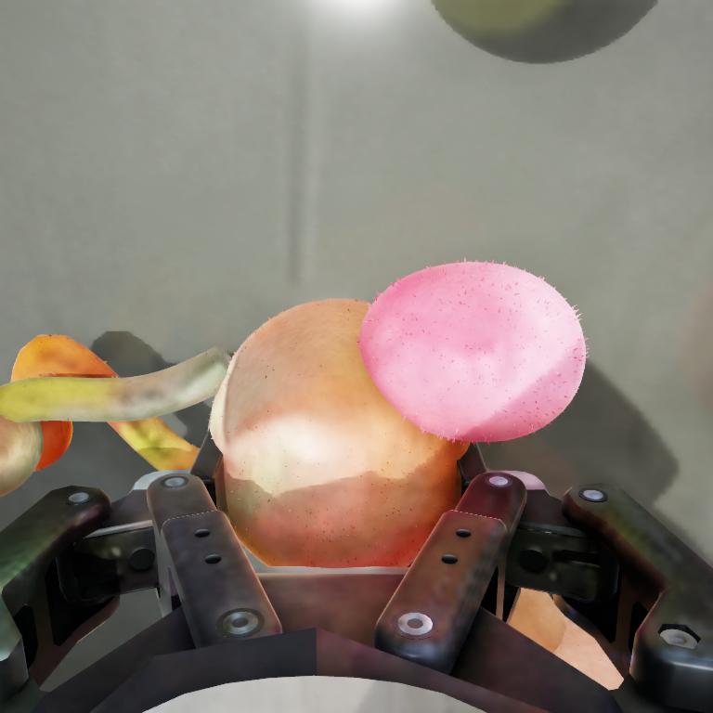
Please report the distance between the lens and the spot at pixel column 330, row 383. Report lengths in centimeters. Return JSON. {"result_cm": 16.7}
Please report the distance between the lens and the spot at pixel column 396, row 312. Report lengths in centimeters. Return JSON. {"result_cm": 16.3}
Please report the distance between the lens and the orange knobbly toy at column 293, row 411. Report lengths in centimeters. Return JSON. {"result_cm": 16.7}
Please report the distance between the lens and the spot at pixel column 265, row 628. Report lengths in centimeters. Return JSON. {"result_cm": 11.1}
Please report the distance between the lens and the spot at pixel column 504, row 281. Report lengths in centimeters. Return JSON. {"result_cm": 16.0}
